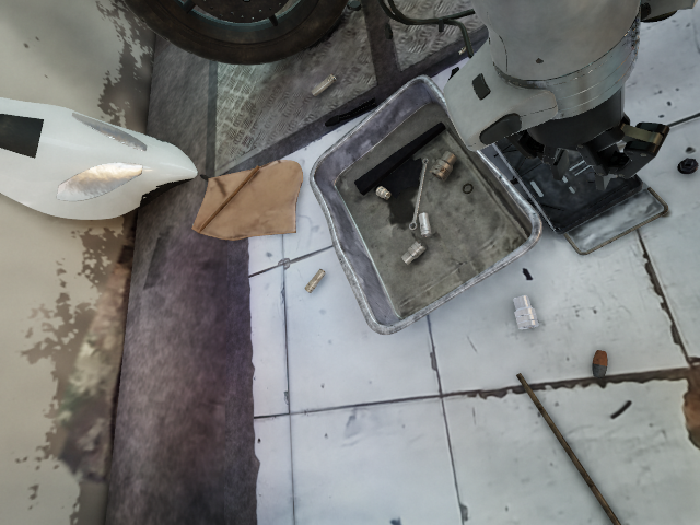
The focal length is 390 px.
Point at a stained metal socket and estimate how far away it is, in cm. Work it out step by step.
Position in the image: (441, 164)
Endpoints: (436, 177), (452, 153)
Apparent size = √((452 - 436)² + (177 - 153)²) = 29 px
Real size ≈ 4.7 cm
Depth = focal length × real size / apparent size = 390 × 4.7 / 29 = 63.2 cm
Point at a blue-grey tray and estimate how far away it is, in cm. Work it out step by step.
Position in the image: (482, 247)
Endpoints: (341, 266), (484, 154)
Apparent size = √((484 - 341)² + (266 - 154)²) = 182 px
Real size ≈ 30.1 cm
Depth = focal length × real size / apparent size = 390 × 30.1 / 182 = 64.5 cm
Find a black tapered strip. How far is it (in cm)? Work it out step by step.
Position in the image: (372, 176)
Endpoints: (357, 189), (444, 124)
Apparent size = √((444 - 357)² + (189 - 124)²) = 109 px
Real size ≈ 19.3 cm
Depth = focal length × real size / apparent size = 390 × 19.3 / 109 = 69.1 cm
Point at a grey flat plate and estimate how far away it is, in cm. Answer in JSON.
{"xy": [621, 221], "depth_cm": 51.2}
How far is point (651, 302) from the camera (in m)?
0.477
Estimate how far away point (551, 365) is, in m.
0.518
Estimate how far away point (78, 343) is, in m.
1.014
